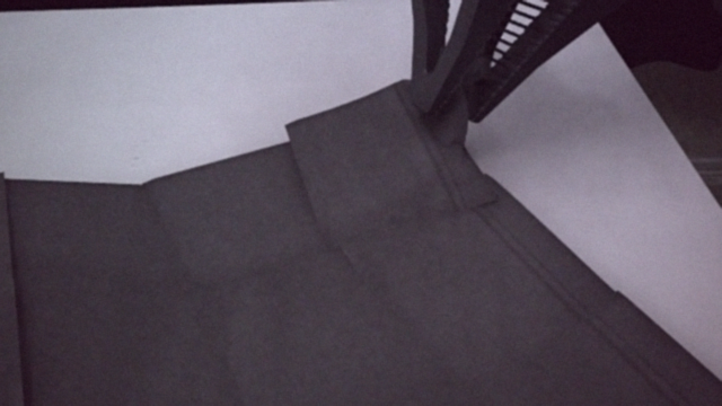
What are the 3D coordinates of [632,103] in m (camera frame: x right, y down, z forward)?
(0.143, -0.052, 0.349)

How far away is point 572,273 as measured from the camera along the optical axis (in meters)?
0.239

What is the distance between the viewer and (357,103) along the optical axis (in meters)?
0.307

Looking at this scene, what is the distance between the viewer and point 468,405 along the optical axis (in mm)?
205

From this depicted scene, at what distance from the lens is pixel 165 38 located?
1.402ft

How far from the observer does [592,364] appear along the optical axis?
212mm

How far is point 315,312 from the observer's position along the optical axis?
236mm

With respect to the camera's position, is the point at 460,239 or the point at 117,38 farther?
the point at 117,38

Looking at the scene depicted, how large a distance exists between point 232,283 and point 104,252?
4.9cm

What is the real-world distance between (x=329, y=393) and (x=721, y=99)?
1.608 meters

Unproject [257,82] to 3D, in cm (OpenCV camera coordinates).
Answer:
(-5.9, -6.9, 37.8)

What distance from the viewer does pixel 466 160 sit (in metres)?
0.279

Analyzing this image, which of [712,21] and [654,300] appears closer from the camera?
[654,300]

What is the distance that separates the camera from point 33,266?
22.8 centimetres

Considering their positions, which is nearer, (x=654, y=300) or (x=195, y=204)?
(x=654, y=300)

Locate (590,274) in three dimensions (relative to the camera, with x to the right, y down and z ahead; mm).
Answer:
(82, 26, 238)

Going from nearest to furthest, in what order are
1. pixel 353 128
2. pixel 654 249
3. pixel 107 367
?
pixel 107 367 < pixel 654 249 < pixel 353 128

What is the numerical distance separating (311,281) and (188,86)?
0.589 feet

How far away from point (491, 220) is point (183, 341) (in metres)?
0.124

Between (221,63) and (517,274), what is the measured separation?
9.35 inches

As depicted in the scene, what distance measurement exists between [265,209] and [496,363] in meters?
0.116

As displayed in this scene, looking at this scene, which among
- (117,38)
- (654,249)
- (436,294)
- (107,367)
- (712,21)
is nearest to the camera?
(107,367)

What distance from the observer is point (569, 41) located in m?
0.268
